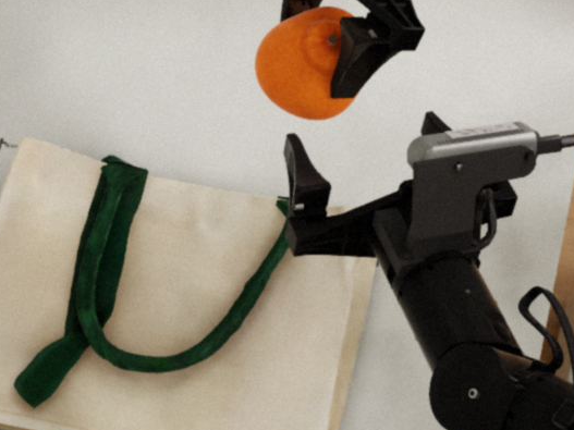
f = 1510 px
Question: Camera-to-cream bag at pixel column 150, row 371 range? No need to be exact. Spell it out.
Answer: four feet

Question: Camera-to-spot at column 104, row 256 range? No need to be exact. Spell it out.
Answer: four feet

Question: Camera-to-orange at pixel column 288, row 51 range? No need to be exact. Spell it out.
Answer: four feet

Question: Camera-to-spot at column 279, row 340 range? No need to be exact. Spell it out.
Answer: four feet

